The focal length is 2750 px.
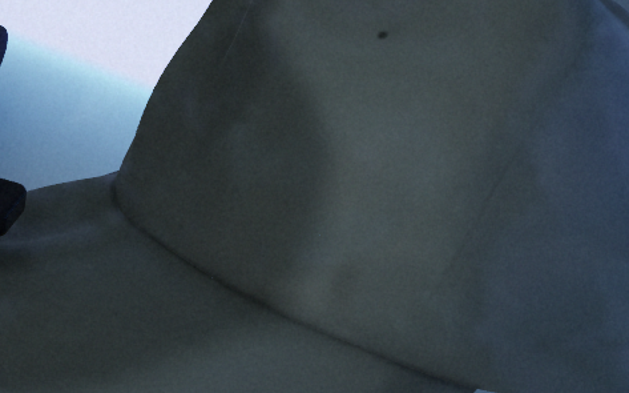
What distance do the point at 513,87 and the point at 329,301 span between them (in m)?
0.075

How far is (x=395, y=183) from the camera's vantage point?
72.9cm

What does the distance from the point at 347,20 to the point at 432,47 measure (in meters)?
0.029

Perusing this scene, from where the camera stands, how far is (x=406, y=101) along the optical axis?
0.737m

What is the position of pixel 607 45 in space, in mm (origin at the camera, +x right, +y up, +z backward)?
(80, 41, -749)

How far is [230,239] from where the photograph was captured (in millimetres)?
744

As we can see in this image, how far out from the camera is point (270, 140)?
749 mm

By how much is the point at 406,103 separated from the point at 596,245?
63mm

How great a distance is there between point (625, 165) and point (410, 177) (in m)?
0.060

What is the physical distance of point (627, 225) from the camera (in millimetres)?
739

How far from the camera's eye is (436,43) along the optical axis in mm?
743

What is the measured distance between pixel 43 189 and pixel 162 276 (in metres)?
0.087

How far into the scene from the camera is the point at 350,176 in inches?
28.98

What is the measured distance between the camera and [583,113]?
2.416ft

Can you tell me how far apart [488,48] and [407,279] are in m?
0.067

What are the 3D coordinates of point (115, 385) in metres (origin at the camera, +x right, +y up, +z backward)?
(-0.052, -0.049, -0.715)

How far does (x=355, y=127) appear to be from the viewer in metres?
0.740

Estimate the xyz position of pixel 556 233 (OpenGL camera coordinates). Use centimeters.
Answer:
(6.4, -1.0, -72.8)
